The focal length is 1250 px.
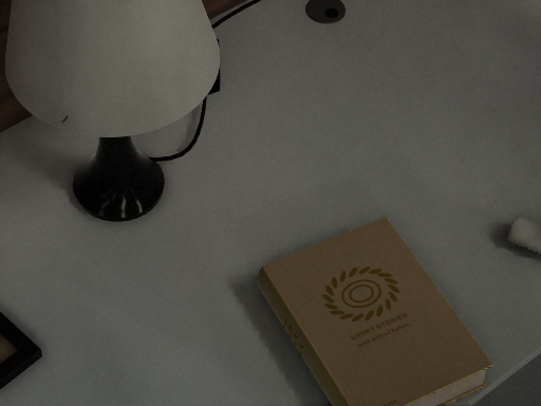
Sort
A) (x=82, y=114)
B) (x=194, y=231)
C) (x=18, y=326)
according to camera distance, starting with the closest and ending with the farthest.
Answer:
(x=82, y=114)
(x=18, y=326)
(x=194, y=231)

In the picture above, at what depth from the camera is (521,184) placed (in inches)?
58.33

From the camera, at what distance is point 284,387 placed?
129.8cm

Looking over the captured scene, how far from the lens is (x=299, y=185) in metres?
1.467

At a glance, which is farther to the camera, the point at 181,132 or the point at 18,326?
the point at 181,132

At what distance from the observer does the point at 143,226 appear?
142.1 cm

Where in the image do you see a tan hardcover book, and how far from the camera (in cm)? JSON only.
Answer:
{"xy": [374, 351], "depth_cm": 127.9}

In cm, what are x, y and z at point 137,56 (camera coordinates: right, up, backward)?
(-12.6, 13.9, -119.4)

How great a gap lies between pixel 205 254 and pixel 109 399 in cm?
20.8

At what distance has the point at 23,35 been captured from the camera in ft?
3.973

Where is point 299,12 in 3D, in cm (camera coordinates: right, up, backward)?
(3.8, 25.1, -165.2)

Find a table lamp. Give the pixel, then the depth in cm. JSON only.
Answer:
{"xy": [82, 76], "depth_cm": 120.0}

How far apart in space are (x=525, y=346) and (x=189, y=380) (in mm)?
360

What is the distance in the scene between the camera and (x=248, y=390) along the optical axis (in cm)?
129.4

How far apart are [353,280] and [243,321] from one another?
126mm

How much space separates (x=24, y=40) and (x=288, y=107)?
42.3 centimetres

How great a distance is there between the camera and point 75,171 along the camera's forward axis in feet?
4.814

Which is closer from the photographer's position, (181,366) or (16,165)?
(181,366)

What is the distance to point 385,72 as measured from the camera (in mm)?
1588
